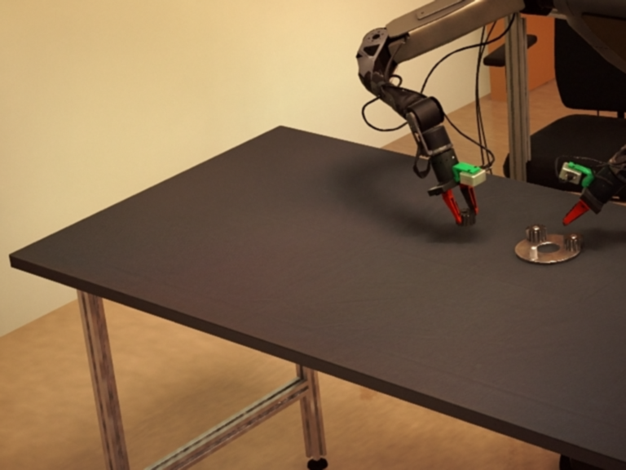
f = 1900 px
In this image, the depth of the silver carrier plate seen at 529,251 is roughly 396 centimetres.
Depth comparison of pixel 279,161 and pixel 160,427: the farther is pixel 160,427.
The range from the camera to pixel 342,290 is 390 centimetres.
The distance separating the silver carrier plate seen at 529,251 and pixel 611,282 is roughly 22 centimetres.
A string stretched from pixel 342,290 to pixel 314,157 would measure 75 centimetres.
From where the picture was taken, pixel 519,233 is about 406 centimetres away.
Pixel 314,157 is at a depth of 458 centimetres.
